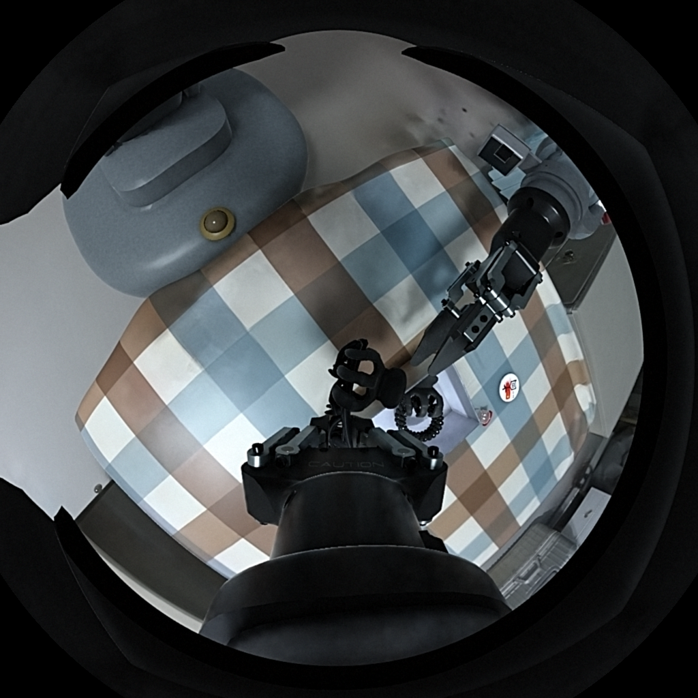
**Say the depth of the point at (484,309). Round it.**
18 centimetres

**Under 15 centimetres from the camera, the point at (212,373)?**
No

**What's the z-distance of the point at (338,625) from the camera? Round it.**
3 centimetres

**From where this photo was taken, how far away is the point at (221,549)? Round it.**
30 centimetres

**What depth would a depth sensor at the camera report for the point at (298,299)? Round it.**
31 centimetres

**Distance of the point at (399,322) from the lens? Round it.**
34 centimetres

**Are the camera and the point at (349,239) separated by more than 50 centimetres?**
No

